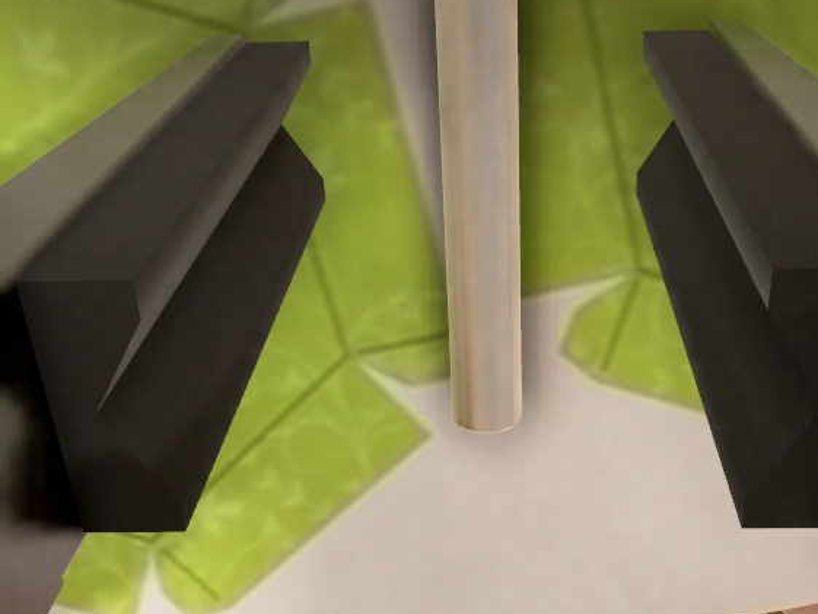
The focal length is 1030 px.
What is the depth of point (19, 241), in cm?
6.9
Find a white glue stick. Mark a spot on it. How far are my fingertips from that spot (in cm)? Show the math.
Where the fingertips would meet: pixel (477, 117), depth: about 12.8 cm
White glue stick: pixel (477, 146), depth: about 14.1 cm
Ahead = object depth - fingertip depth = 14.1 - 12.8 = 1.3 cm
Right of the fingertips: about 0.0 cm
Down from the fingertips: about 0.1 cm
Total distance = sqrt(ahead^2 + right^2 + down^2) = sqrt(1.3^2 + 0.0^2 + 0.1^2) = 1.3 cm
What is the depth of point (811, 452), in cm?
6.9
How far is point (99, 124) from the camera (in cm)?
9.2
